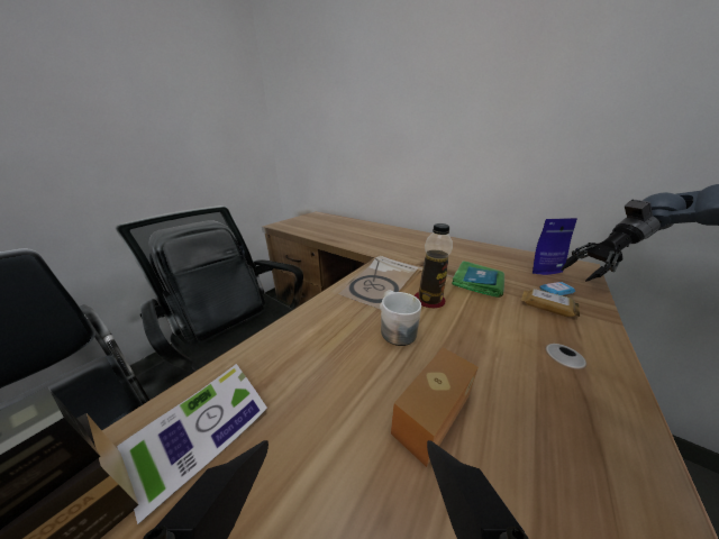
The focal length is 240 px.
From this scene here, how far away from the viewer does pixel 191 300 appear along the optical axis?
38.31 inches

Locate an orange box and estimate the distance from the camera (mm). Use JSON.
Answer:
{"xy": [412, 420], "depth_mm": 328}

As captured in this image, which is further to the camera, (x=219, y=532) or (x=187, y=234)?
(x=187, y=234)

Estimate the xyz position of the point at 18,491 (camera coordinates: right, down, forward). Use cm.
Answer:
(-31.8, 20.7, 22.0)

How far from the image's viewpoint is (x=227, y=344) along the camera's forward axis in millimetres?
1012

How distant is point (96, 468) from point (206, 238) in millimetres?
920

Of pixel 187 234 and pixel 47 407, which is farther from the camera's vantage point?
pixel 187 234

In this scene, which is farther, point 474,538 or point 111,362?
point 111,362

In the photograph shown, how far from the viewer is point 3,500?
8.43 inches

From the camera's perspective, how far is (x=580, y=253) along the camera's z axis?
0.762 m

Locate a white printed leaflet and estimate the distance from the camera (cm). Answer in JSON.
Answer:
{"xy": [157, 449], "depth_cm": 36.0}

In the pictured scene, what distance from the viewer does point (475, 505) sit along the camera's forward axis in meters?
0.078

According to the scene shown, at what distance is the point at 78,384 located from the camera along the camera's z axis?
0.885 meters

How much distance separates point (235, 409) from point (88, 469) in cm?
17.6

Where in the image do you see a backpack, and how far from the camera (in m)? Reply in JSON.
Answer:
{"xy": [191, 263], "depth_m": 0.983}

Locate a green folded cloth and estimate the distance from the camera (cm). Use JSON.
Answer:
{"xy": [460, 273], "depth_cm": 81.2}

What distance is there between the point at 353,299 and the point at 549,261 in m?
0.726

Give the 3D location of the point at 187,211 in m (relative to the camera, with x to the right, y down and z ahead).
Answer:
(-0.814, -0.273, 1.115)

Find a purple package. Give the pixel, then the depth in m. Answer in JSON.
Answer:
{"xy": [560, 235], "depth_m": 0.830}

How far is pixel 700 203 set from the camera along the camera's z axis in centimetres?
62.4

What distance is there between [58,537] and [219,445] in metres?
0.154

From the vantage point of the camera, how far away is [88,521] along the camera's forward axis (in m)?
0.265
